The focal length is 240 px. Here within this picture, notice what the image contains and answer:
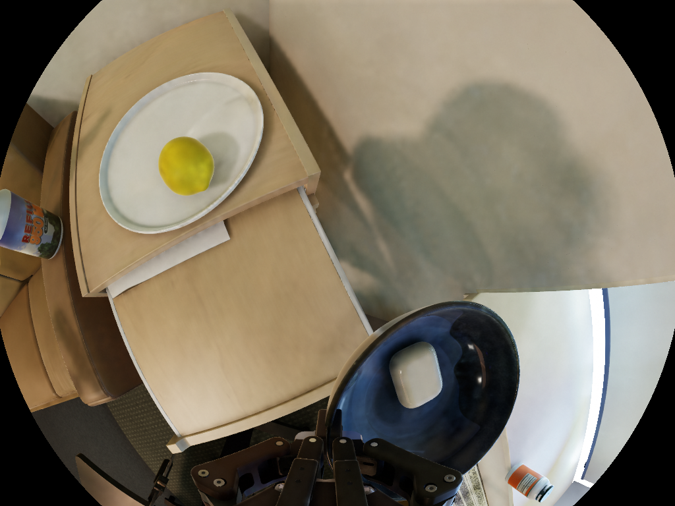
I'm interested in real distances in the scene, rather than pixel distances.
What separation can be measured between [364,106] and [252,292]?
30.4 centimetres

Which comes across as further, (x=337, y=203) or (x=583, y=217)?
(x=337, y=203)

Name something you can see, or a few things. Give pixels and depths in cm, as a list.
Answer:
- white earbud case (413, 375): 17.2 cm
- yellow lemon (194, 167): 20.0 cm
- open wooden drawer (246, 317): 28.2 cm

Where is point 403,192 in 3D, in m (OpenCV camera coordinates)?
(0.095, -0.087, 0.326)

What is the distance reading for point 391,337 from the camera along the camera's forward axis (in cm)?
18.4

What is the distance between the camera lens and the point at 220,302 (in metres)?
0.278

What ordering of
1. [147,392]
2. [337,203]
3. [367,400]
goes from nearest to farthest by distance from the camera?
[367,400] < [337,203] < [147,392]

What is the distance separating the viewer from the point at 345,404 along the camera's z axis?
17.1 centimetres

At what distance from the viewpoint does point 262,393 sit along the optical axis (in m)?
0.270

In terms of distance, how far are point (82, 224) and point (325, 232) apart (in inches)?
29.98

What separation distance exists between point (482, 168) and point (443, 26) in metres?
0.139

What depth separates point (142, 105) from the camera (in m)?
0.240

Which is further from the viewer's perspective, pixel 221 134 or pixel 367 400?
pixel 221 134

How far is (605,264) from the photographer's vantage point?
0.095 meters

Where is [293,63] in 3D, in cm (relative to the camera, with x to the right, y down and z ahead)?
(-10.4, -45.0, 43.4)

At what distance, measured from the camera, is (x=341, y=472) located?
7.5 centimetres

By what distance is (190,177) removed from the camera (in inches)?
7.98

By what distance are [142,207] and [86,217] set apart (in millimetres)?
131
